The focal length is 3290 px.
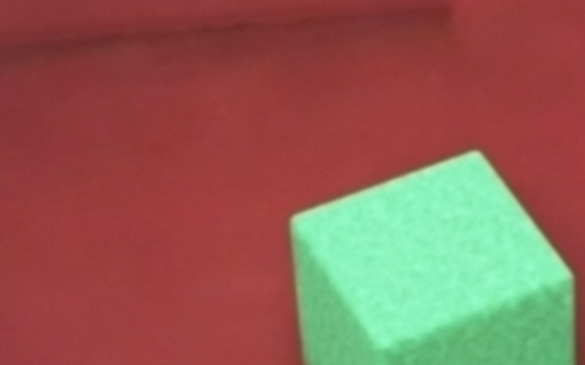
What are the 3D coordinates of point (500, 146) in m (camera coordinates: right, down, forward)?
(0.062, -0.011, 0.978)

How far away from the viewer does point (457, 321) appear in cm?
84.7

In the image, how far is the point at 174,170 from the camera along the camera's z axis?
3.215ft

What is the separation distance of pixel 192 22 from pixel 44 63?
0.159 ft

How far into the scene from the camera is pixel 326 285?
0.866 m

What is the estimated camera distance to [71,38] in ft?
3.373

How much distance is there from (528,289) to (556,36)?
0.178 m

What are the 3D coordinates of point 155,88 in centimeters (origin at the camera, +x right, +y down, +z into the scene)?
(-4.2, -2.9, 100.8)

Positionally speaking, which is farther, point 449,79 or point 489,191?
point 449,79

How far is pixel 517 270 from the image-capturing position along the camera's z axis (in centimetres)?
85.8

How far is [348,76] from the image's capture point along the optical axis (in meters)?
1.006

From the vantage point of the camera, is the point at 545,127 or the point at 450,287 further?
the point at 545,127

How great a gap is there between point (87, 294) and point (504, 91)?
146 mm

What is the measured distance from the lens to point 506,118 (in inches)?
38.85

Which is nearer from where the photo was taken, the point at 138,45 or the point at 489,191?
the point at 489,191

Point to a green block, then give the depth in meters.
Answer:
(419,301), 0.852 meters

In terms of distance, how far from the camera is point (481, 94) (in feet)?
3.266

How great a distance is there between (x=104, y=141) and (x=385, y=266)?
0.512 ft
